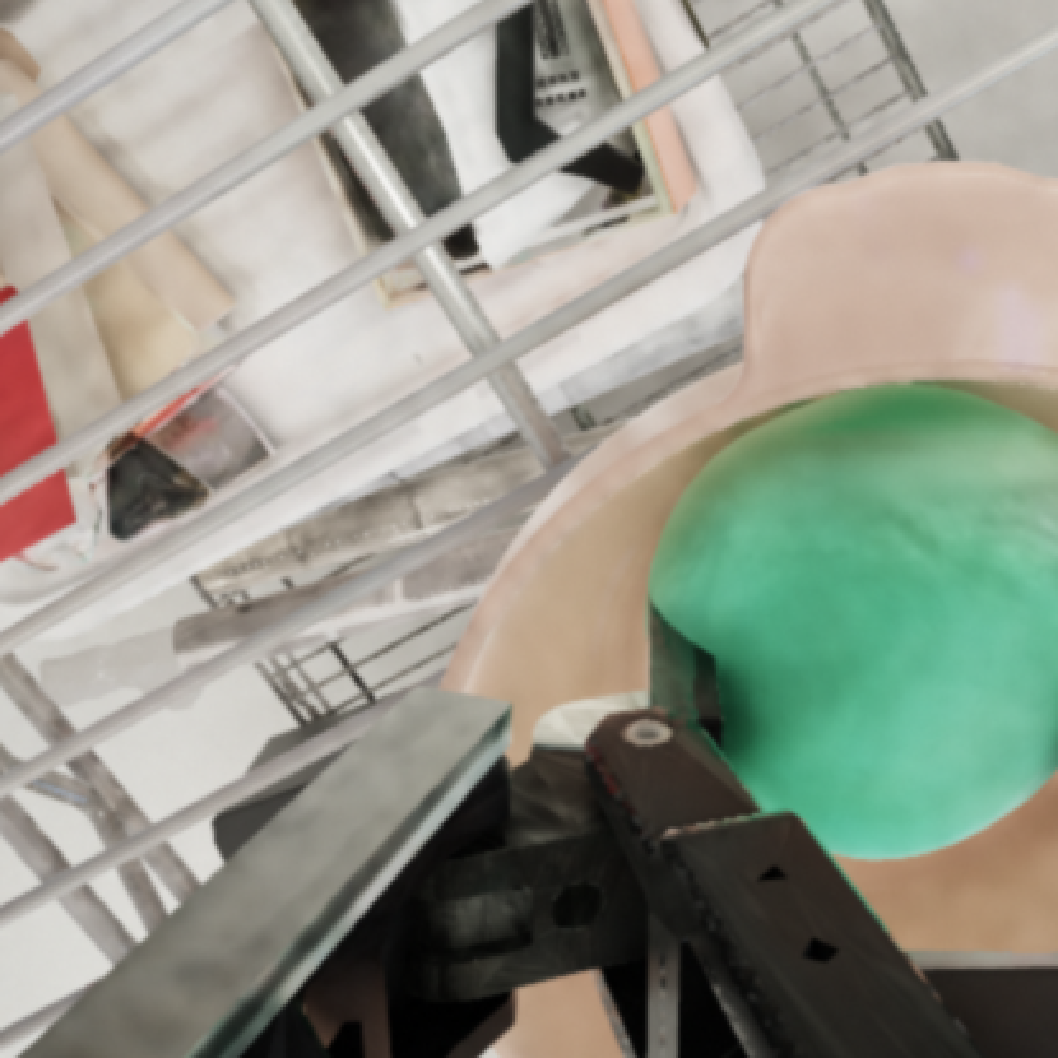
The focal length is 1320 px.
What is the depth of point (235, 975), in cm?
8.4
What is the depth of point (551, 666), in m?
0.19
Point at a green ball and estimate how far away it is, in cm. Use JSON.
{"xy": [852, 620], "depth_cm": 13.4}
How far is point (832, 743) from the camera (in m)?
0.14
